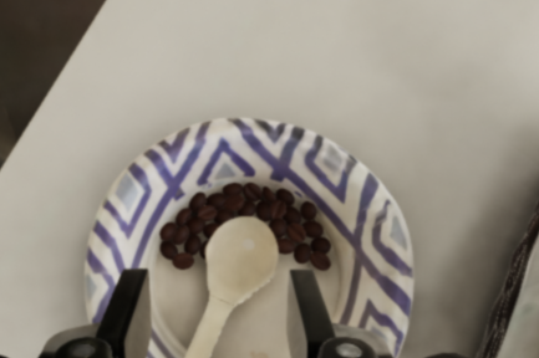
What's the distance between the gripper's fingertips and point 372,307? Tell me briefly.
roughly 122mm
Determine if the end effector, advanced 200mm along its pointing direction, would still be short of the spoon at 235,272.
Nope
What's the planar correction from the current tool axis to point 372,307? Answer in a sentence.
Aligning the claw with point 372,307 in the gripper's own frame takes 70mm to the right and 53mm down.
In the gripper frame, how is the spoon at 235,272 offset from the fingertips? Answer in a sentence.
You'd move 7mm to the right, 50mm down and 114mm forward.
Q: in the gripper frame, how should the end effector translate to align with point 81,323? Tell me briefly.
About 72mm to the left and 74mm down.
